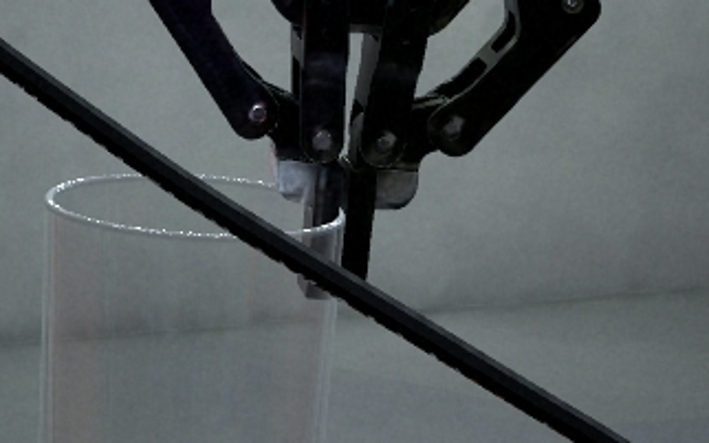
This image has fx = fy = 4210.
Depth estimate for point (432, 245), please. [meters] Number only. 2.50
Depth estimate for point (694, 58), please. [meters] Number only. 2.57
Depth estimate for point (516, 34), please. [meters] Number only. 1.13
Depth estimate for point (694, 408), please. [meters] Number only. 2.27
Depth estimate for point (483, 252), please. [meters] Number only. 2.52
